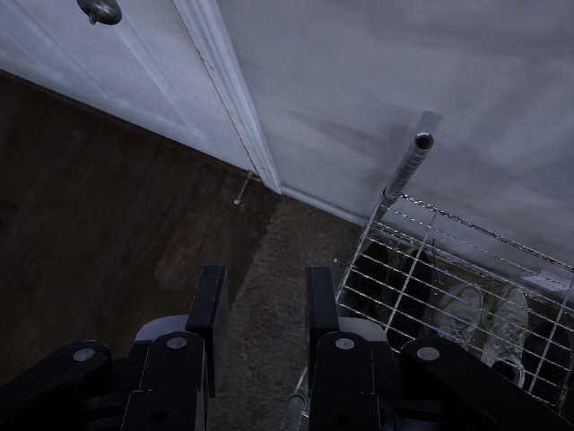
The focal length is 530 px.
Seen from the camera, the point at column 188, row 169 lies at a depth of 154 cm.
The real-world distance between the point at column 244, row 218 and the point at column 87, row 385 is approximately 140 cm.
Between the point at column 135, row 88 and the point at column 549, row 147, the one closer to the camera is the point at column 549, row 147.
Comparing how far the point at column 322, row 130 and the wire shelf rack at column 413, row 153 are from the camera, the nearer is the wire shelf rack at column 413, row 153.
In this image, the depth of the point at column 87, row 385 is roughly 11 cm.
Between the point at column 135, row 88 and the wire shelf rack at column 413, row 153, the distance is 71 cm.
